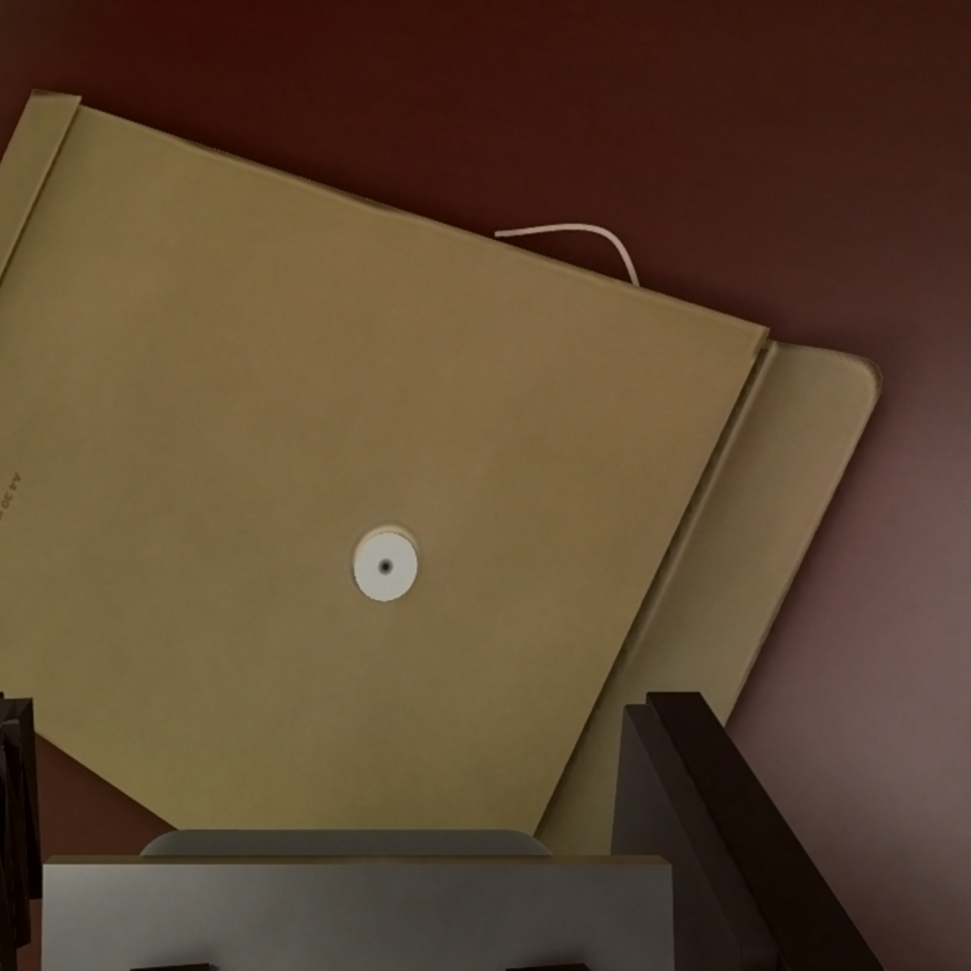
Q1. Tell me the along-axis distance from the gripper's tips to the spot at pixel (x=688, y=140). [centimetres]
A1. 31.0 centimetres along the approach axis.

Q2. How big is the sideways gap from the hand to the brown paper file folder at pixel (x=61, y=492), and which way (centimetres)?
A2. Should be 10.1 centimetres to the left.

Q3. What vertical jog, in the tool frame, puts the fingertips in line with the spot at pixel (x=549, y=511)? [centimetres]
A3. The gripper's vertical error to the spot at pixel (x=549, y=511), expressed in its own frame, is 5.6 centimetres down.

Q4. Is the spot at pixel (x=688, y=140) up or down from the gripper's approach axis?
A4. In the gripper frame, pointing straight at the spot at pixel (x=688, y=140) requires the gripper to move up.

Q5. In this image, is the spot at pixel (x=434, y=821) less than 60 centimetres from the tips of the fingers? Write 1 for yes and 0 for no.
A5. 1

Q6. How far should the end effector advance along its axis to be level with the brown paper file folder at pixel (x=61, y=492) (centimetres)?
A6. The brown paper file folder at pixel (x=61, y=492): 34.8 centimetres.

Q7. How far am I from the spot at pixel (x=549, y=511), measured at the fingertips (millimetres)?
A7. About 273 millimetres straight-line.

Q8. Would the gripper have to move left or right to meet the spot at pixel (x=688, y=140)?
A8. Confirmed: right.

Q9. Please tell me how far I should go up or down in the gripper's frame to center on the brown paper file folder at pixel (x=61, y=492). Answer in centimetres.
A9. In the end effector's frame, the vertical correction needed to align with the brown paper file folder at pixel (x=61, y=492) is 8.2 centimetres down.

